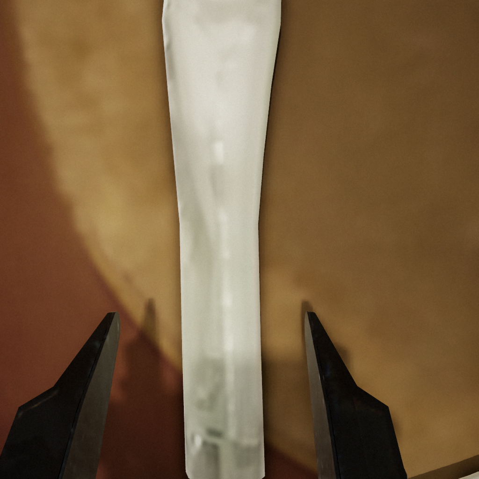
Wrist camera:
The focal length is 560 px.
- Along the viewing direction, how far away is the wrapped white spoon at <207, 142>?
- 15.4 cm
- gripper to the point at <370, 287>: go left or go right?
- right
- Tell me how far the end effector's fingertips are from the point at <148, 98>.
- 7.2 cm
